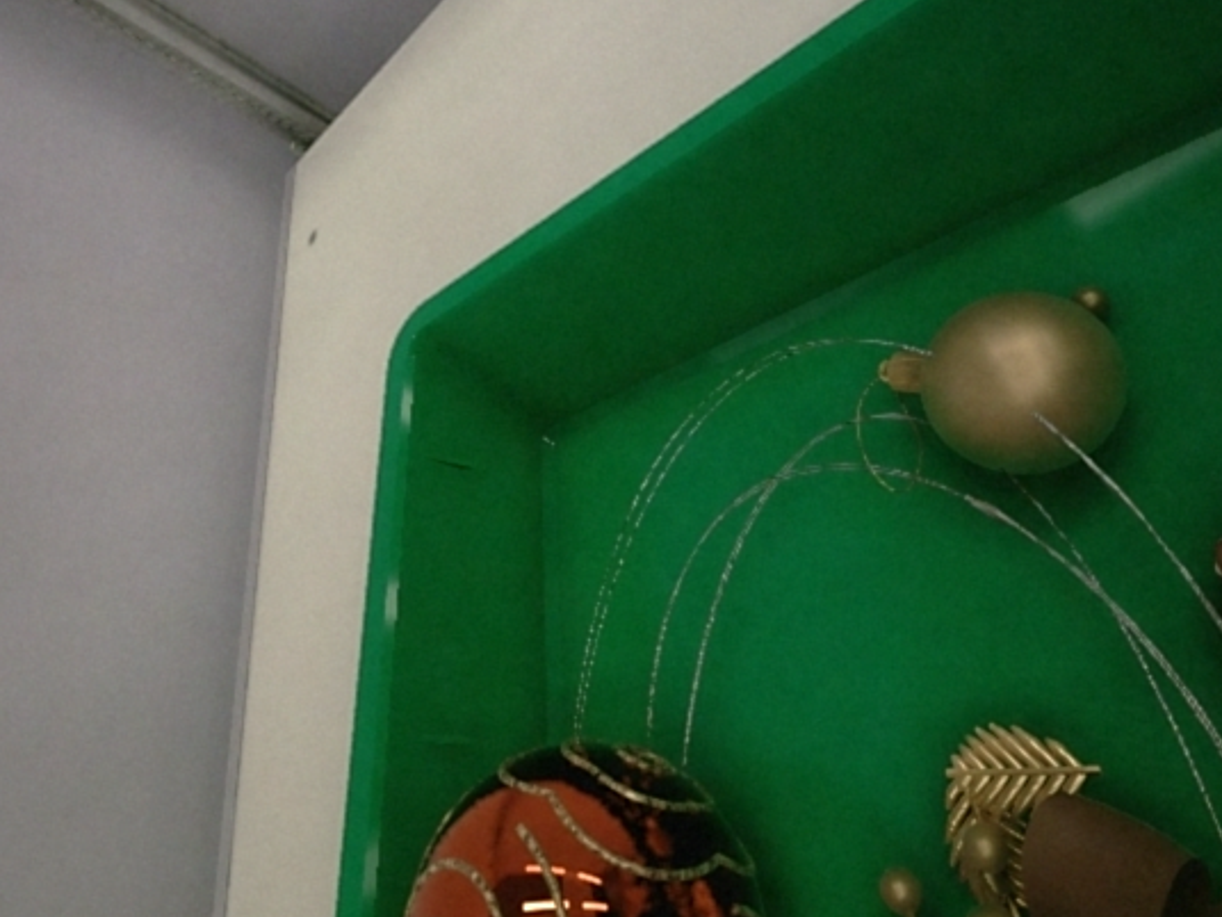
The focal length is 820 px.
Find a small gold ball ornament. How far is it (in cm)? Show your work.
Pixel: (1061, 359)
Endpoints: (969, 460), (1036, 292)
Size in the image = sqrt((1036 - 969)**2 + (460 - 292)**2) = 181 px
Actual size ~ 3.1 cm
Depth = focal length * actual size / size in the image = 820 * 3.1 / 181 = 14.0 cm
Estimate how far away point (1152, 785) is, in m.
0.128
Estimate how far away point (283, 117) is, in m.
0.578
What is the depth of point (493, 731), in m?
0.199
